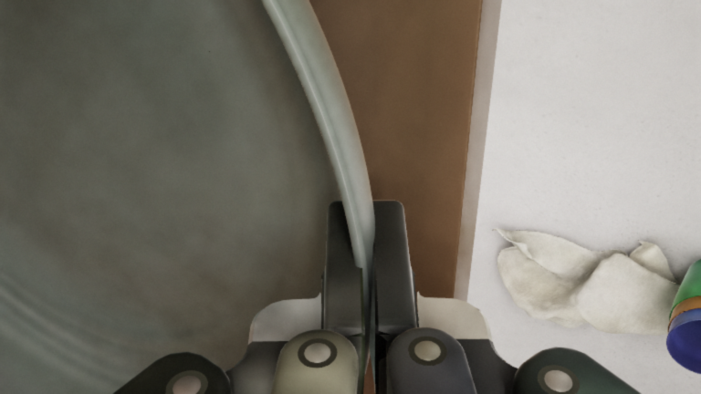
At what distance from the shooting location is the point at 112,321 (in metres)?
0.235

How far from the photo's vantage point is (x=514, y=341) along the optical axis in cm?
90.5

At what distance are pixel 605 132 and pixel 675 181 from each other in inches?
3.44

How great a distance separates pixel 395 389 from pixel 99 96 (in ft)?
0.385

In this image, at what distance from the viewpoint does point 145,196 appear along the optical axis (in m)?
0.183

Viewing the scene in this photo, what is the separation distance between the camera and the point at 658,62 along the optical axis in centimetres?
61.6

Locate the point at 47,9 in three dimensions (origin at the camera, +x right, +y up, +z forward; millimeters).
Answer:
(-74, 46, 159)

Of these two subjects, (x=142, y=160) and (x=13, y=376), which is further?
(x=13, y=376)

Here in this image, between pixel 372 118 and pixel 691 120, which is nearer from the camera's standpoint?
pixel 372 118

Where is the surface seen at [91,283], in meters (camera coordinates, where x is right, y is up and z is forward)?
(-0.089, -0.030, 0.224)

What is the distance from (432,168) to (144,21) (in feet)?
0.247

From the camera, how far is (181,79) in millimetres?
153

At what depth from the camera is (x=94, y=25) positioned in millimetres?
155

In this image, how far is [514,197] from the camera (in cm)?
77.3

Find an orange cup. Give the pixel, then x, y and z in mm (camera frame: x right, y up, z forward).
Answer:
(681,308), at (330, -112, 648)

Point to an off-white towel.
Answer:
(612,285)

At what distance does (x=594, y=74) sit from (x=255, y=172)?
1.869ft

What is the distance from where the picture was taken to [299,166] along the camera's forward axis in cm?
15.1

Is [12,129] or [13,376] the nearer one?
[12,129]
